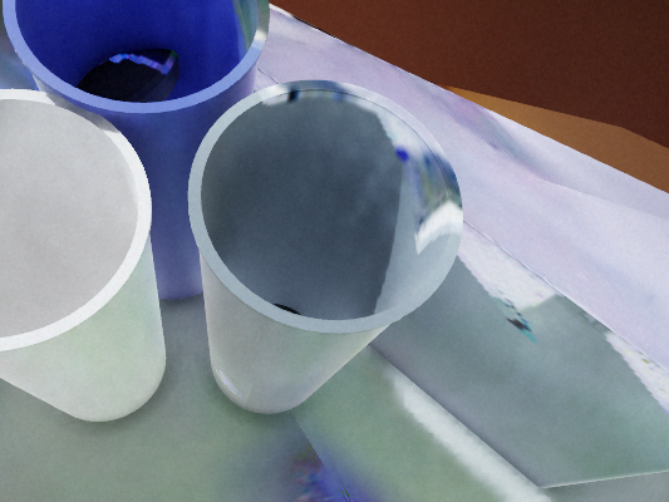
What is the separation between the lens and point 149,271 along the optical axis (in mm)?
187

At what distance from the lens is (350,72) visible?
233 mm

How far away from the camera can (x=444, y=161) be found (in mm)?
171

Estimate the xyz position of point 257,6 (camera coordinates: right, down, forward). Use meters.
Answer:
(-0.021, -0.067, 0.182)

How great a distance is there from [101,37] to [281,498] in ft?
0.684

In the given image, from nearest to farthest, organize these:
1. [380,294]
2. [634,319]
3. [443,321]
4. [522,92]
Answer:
[634,319]
[380,294]
[443,321]
[522,92]

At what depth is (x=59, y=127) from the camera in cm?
17.5

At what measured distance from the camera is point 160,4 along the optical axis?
21.6 cm

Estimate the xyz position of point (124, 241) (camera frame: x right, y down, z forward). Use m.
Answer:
(-0.074, -0.003, 0.231)

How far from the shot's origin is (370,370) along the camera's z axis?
329mm

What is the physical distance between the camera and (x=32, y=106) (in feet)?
0.549

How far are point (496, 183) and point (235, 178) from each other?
8.6cm

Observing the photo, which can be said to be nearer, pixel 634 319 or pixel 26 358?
pixel 26 358

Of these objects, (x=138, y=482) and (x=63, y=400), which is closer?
(x=63, y=400)

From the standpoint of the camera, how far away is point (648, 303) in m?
0.207

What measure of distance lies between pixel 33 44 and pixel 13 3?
0.017 m

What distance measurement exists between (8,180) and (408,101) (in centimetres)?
13.2
